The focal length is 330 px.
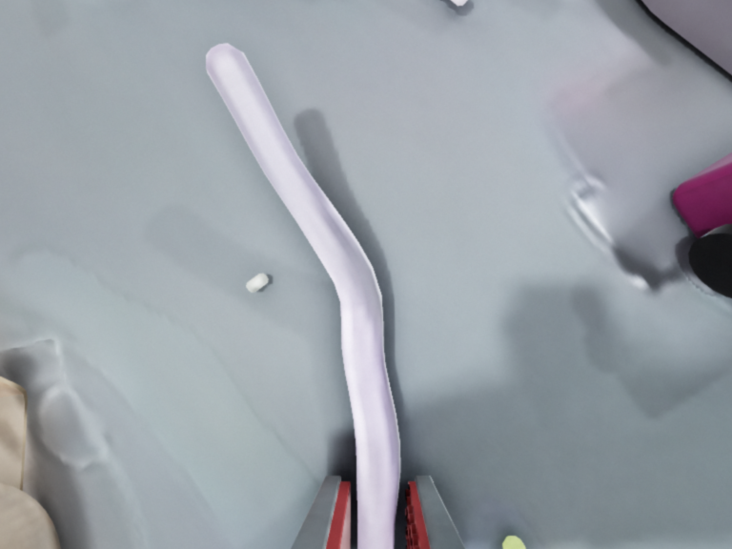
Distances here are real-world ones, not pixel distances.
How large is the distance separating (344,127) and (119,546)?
150mm

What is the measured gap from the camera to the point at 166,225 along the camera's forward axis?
0.112 m

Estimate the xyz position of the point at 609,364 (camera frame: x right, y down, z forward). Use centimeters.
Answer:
(7.9, 2.9, 10.2)

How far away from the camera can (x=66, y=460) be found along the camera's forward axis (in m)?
0.105

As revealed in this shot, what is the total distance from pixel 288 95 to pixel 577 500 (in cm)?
16.2

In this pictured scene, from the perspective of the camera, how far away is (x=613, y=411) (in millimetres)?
100

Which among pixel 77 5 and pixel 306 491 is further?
pixel 77 5

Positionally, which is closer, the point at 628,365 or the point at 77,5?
the point at 628,365

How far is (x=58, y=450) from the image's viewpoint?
0.344 feet

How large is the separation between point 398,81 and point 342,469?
0.426 feet

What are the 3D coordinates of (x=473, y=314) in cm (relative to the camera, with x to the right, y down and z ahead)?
(3.5, 1.3, 10.5)

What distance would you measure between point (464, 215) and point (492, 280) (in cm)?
2.3

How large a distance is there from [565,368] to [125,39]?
187 mm

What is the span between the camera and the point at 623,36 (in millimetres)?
115

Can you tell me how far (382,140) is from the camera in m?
0.113

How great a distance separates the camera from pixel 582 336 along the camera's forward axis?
10.3 cm

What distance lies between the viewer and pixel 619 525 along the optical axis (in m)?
0.097

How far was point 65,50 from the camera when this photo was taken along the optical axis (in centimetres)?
12.1

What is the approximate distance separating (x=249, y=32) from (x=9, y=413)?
0.481 ft

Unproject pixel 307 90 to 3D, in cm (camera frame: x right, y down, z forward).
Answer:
(-2.0, -6.3, 11.6)
